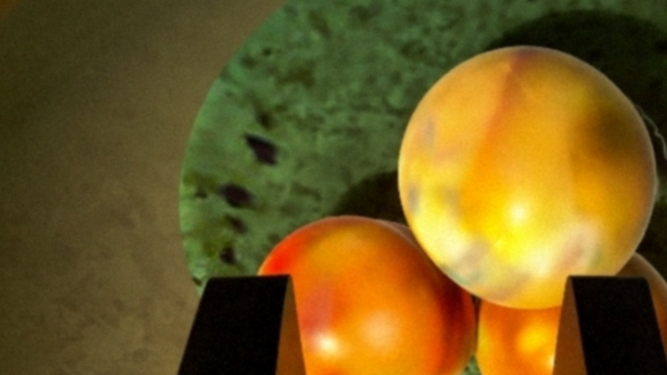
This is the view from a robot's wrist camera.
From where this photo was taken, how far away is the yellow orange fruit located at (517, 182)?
7.4 inches

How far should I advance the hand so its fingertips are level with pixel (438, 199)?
4.0 inches

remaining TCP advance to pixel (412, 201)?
4.3 inches

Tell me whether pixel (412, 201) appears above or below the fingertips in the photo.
Above

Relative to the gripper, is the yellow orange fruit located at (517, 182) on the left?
No

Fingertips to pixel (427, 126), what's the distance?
4.9 inches

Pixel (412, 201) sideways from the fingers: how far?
Left by 0.1 inches

